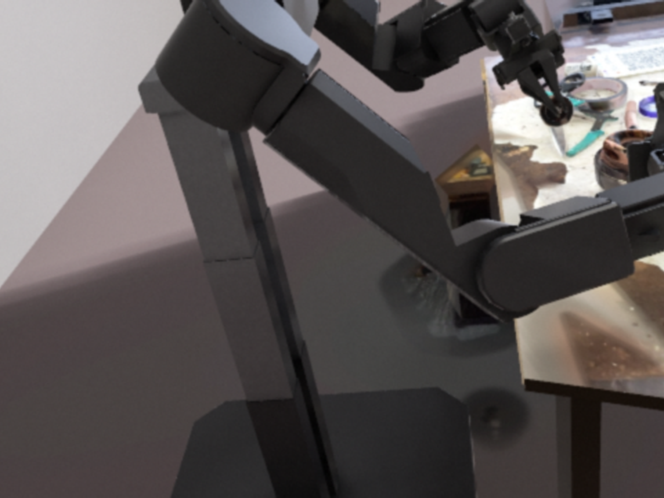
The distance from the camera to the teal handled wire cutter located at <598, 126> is 1.38 metres.
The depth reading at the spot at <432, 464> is 1.53 metres.
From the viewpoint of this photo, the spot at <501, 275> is 0.81 metres away.
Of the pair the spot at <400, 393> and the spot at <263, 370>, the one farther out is the spot at <400, 393>.
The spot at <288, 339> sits 1.30 metres from the camera.
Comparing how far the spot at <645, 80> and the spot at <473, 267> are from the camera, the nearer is the spot at <473, 267>.
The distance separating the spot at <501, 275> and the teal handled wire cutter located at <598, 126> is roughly 0.69 metres.
